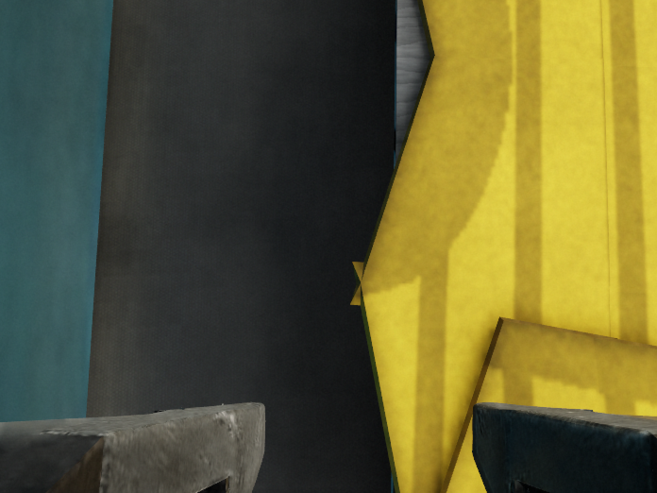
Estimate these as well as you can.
pixel (392,427) ahead of fingertips along the gripper's axis:
4 centimetres
pixel (523,42) sideways distance from gripper:
right by 5 centimetres
Euclidean distance to pixel (522,370) from fingertips:
6 centimetres
